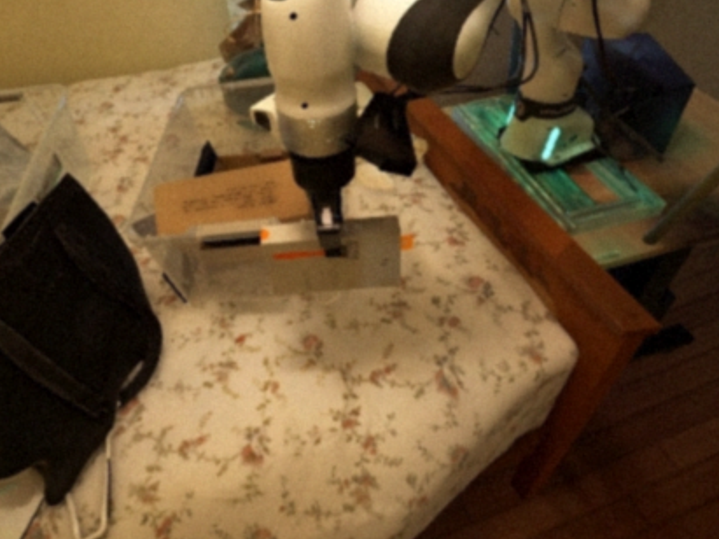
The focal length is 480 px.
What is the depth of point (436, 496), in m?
0.841
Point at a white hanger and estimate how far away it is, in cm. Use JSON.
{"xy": [91, 538], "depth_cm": 70.4}
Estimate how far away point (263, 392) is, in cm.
86.7
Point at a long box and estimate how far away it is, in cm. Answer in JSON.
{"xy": [298, 242], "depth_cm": 63.7}
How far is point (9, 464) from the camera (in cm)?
68.2
